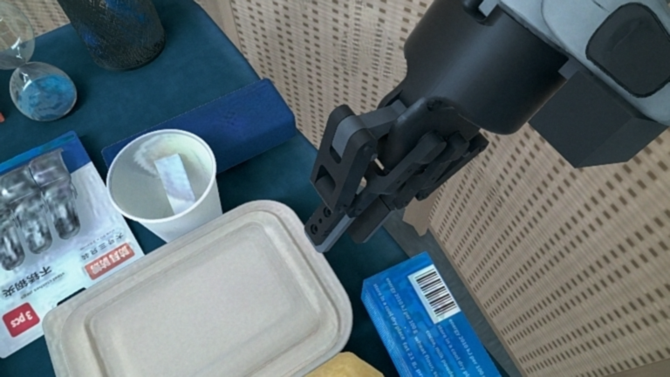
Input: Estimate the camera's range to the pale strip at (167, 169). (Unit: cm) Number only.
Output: 37.0
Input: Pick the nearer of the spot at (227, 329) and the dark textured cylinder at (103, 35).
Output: spot at (227, 329)
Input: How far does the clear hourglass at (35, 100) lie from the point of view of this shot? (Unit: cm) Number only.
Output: 43.5
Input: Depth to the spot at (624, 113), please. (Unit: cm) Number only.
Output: 16.3
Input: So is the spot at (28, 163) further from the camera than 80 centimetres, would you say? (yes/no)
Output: no
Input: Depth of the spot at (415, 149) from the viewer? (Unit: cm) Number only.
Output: 24.8
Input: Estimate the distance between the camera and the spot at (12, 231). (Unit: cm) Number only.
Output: 38.4
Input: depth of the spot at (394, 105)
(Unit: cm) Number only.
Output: 23.5
